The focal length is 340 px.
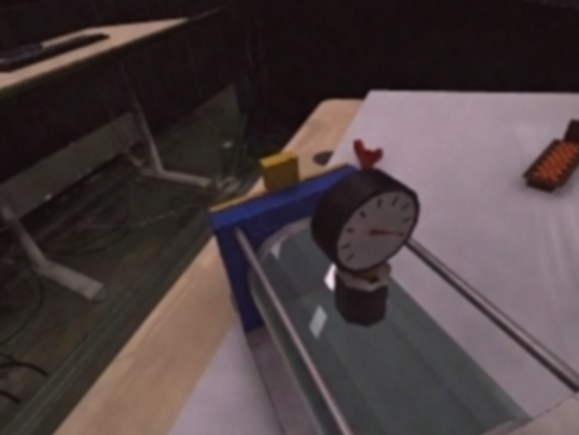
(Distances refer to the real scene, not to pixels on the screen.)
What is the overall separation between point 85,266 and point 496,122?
4.604 ft

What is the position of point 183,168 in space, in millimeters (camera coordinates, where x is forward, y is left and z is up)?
(1793, 615, 289)

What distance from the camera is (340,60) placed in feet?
5.28

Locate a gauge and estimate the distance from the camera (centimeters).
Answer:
(369,231), 14.2 centimeters

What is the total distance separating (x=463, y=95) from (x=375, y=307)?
62.1cm

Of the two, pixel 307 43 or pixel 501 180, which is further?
pixel 307 43

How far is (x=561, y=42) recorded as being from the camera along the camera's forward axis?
1319 millimetres

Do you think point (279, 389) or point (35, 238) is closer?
point (279, 389)

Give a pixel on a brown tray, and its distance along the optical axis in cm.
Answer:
[549,173], 42.7 cm

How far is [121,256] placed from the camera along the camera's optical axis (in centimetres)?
130.3

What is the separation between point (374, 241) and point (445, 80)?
1.65 meters

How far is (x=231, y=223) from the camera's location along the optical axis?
0.21 metres

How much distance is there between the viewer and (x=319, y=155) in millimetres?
581

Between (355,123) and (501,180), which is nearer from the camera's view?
(501,180)

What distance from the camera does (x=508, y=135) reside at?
530 millimetres

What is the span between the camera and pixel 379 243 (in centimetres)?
15.0

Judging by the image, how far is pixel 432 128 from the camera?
56.7cm

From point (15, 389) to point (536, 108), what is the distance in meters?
1.41

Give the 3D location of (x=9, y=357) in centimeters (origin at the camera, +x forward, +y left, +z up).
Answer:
(99.1, 89.7, -43.6)
